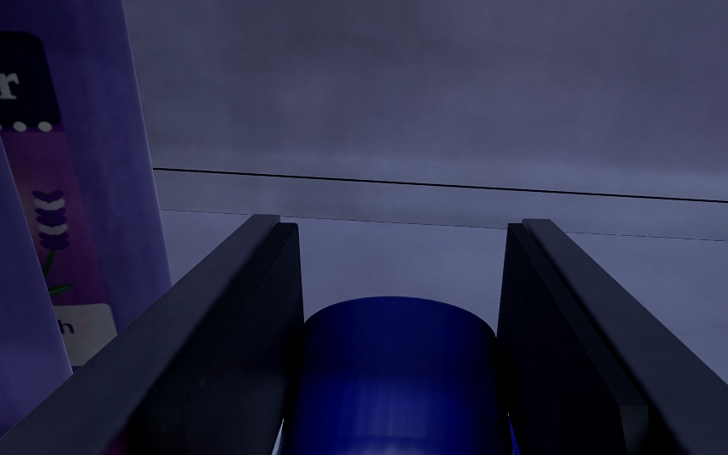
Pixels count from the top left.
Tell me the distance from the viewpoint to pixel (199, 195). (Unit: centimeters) The distance from the camera to pixel (199, 195) is 43.6 centimetres.
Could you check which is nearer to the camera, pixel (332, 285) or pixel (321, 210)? Comparing pixel (332, 285) with pixel (321, 210), the nearer to the camera is pixel (332, 285).
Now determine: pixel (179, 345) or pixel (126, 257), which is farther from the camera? Ranking pixel (179, 345) and pixel (126, 257) by depth, the farther comes out as pixel (126, 257).
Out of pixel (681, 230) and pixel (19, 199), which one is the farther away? Comparing how far pixel (681, 230) and pixel (19, 199) are from the camera, the farther is pixel (681, 230).
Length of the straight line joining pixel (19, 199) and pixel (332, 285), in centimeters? Pixel (19, 199) and pixel (332, 285) are 22.0 centimetres apart.
